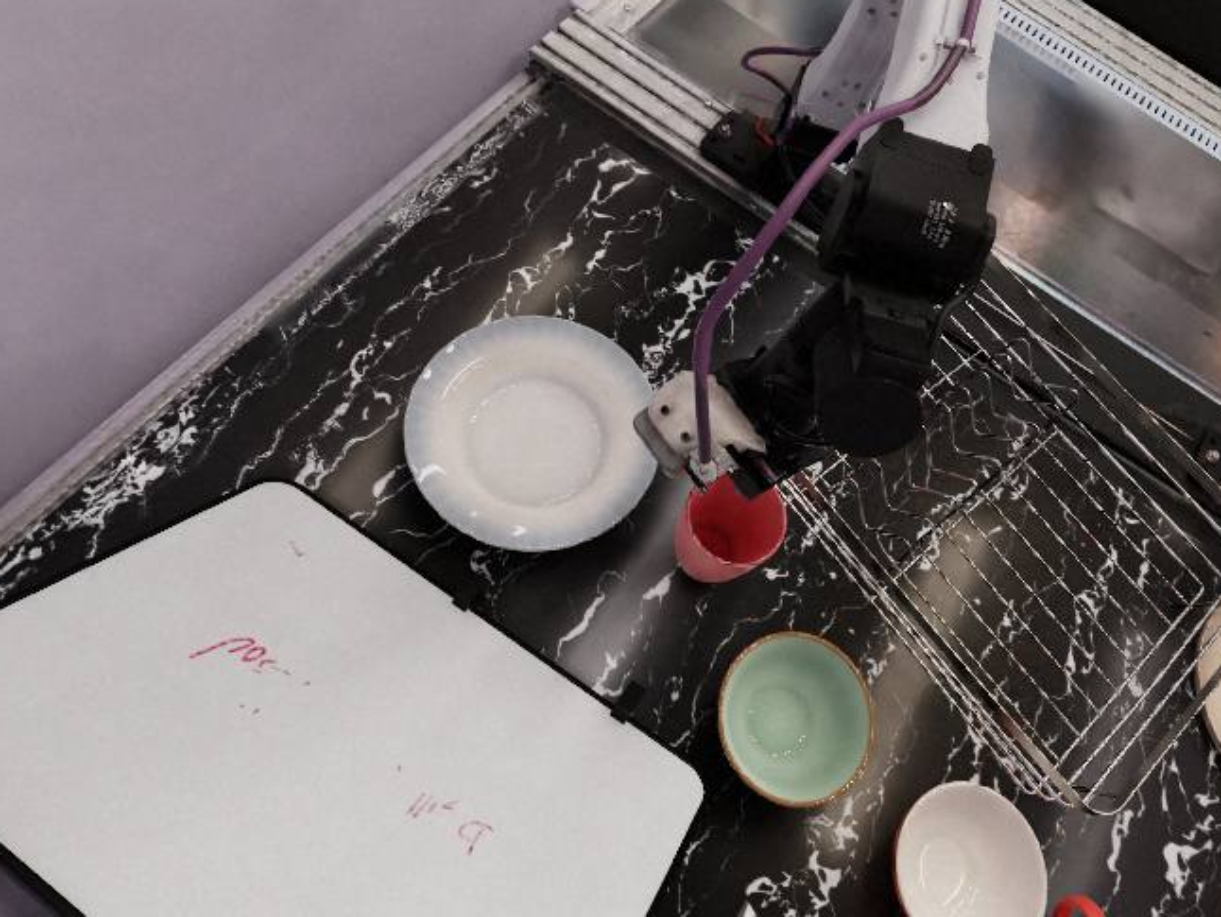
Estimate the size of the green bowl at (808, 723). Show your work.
Actual size ≈ 12.2 cm
Edges: (716, 719), (875, 719)
Apparent size = 875 − 716 = 159 px
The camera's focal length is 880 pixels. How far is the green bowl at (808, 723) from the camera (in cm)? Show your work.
Depth = focal length × actual size / apparent size = 880 × 12.2 / 159 = 67.5 cm
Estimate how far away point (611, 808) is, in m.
0.58
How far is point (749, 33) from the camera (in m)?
1.04
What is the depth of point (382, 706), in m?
0.57
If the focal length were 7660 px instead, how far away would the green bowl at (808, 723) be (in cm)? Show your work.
Depth = focal length × actual size / apparent size = 7660 × 12.2 / 159 = 587.7 cm
